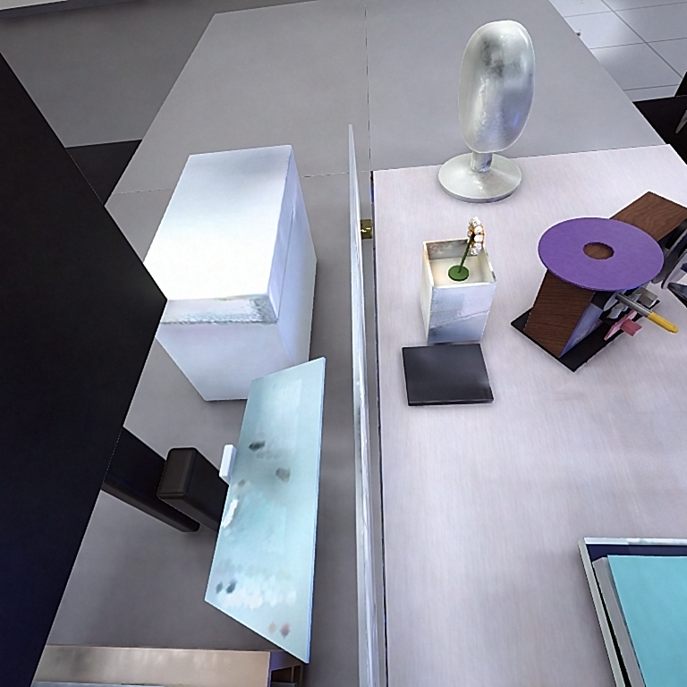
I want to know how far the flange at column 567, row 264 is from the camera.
~48.3 cm
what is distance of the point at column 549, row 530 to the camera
~46.3 cm
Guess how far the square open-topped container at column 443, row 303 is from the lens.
~54.8 cm
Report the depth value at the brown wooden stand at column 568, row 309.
~51.8 cm
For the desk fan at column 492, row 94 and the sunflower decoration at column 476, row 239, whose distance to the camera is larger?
the desk fan
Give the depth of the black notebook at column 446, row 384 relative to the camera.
~57.2 cm
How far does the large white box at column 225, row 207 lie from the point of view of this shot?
~51.2 cm
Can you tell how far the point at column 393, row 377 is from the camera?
~60.0 cm
